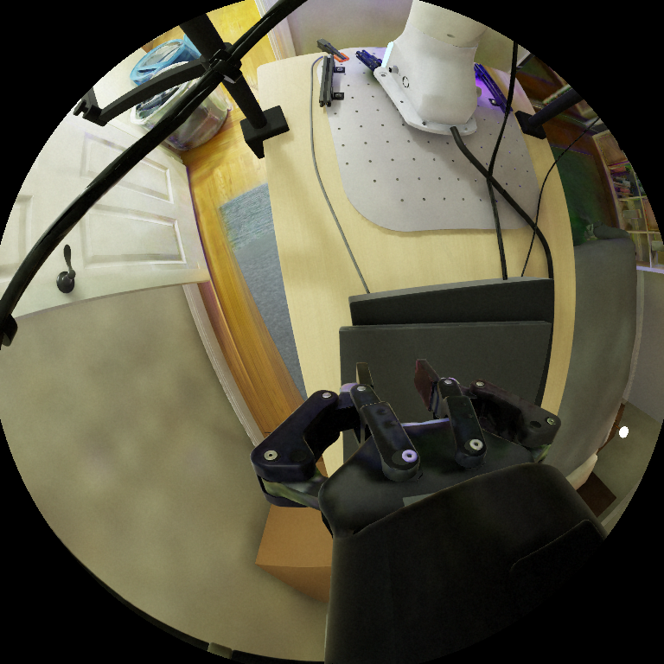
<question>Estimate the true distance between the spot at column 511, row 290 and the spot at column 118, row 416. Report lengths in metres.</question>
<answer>approx. 1.078 m</answer>
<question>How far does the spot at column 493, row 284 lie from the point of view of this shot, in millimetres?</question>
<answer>approx. 275 mm</answer>
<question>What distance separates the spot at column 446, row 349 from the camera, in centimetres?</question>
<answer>approx. 27.6 cm</answer>
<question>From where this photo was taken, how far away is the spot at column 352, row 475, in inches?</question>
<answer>approx. 2.7 in</answer>
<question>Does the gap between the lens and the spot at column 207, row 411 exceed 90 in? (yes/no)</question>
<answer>no</answer>
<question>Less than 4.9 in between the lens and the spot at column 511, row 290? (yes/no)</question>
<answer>no</answer>
